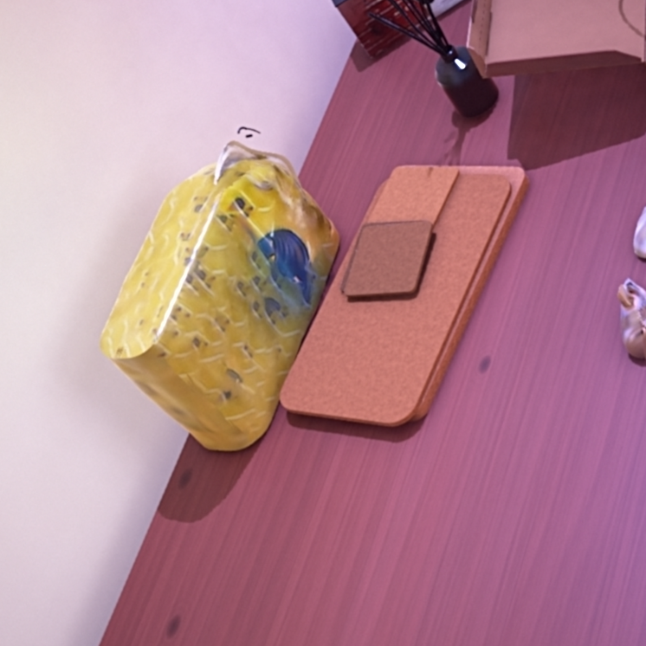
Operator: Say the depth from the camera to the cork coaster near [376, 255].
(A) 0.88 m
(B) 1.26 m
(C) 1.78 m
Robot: C
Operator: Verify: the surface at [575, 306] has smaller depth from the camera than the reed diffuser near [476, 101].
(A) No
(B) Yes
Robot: B
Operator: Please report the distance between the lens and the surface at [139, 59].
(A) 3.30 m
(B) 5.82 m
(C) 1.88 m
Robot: C
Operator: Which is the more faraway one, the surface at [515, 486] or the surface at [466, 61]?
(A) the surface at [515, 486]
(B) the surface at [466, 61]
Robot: B
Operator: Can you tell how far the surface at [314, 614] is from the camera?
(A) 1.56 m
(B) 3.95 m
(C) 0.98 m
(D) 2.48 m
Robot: A
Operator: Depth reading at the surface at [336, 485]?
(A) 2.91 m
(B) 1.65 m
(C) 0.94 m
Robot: B
